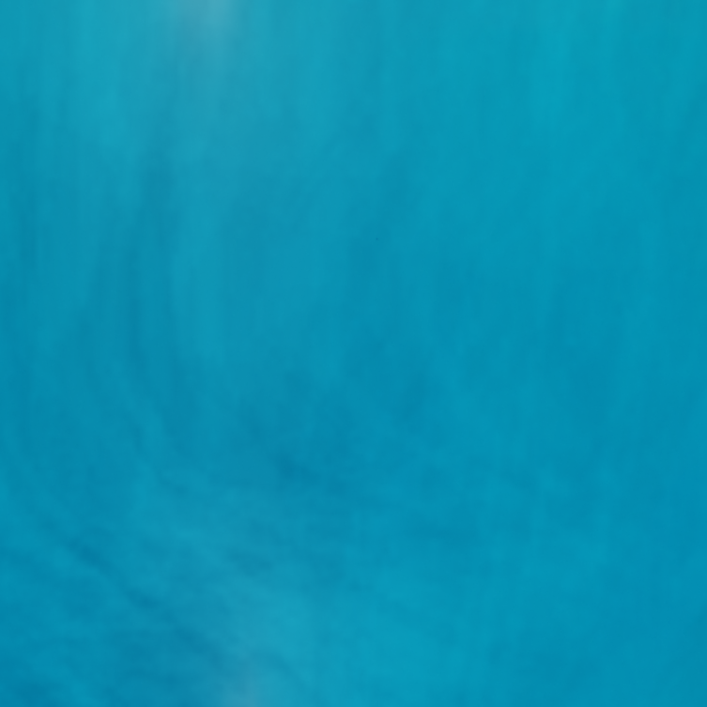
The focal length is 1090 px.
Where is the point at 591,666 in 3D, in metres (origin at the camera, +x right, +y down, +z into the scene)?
(0.021, 0.028, 0.098)

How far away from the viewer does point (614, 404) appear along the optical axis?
3.55 inches

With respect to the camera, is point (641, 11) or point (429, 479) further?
point (429, 479)

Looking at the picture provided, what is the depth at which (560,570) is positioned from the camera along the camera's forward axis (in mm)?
98

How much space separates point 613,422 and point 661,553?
0.039ft

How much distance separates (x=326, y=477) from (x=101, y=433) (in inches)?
0.85

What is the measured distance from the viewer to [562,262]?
3.41 inches

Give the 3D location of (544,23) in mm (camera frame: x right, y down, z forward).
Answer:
(14, -24, 79)

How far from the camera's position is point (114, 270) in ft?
0.27

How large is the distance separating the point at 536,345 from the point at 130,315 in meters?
0.03

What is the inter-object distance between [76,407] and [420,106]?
36 mm

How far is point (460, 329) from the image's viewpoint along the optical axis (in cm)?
9.2

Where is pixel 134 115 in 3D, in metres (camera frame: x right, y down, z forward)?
(-0.016, -0.017, 0.078)

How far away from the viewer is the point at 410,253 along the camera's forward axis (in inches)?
3.50

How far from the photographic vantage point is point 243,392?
0.09 meters

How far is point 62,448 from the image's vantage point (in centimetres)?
8.6

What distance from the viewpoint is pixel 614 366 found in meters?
0.09

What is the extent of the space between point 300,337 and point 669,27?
0.04 metres
